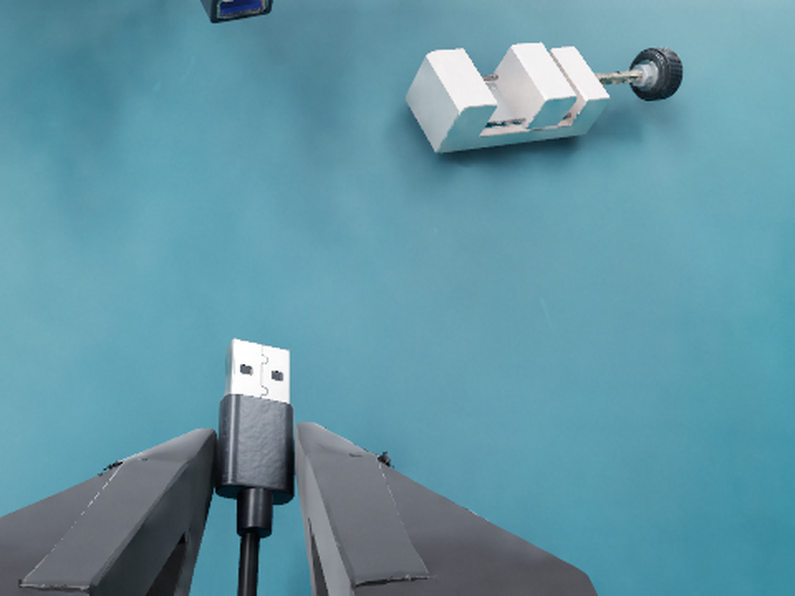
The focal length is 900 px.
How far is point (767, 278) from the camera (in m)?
0.307
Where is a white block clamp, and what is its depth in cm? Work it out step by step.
Pixel: (505, 96)
Edge pixels: (538, 43), (550, 139)
Apparent size = sqrt((550 - 538)^2 + (139 - 43)^2) = 97 px
Physical size ≈ 3.2 cm
Distance from the camera = focal length * physical size / apparent size = 900 * 3.2 / 97 = 29.7 cm
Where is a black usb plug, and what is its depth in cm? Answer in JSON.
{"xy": [247, 424], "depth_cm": 16.3}
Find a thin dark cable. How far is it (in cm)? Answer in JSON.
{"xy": [244, 585], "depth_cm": 15.1}
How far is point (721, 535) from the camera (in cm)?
24.4
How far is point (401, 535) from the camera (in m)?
0.103
